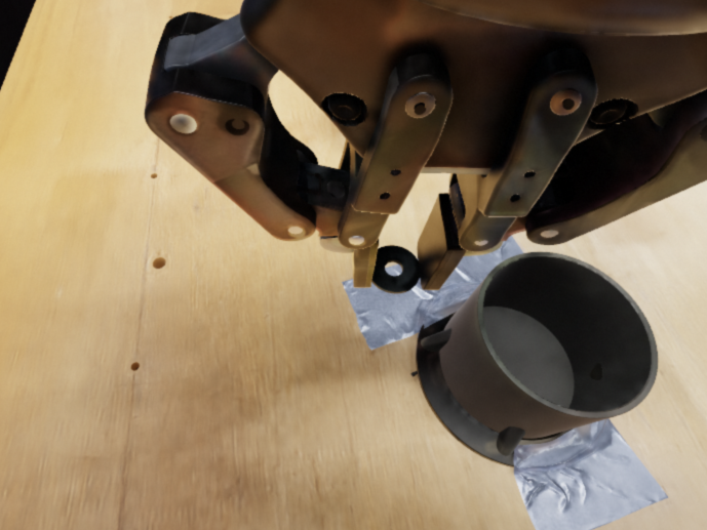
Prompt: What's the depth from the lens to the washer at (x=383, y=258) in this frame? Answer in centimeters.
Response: Approx. 17.5 cm.

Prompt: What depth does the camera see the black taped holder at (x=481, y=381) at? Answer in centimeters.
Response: Approx. 21.0 cm.

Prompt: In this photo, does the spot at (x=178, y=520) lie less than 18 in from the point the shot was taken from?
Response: Yep.

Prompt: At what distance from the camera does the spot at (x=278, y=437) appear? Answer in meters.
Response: Approx. 0.233 m.

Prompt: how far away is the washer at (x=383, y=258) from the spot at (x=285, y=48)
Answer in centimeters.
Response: Approx. 11.2 cm.

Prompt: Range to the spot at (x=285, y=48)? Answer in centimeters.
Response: Approx. 7.1 cm.

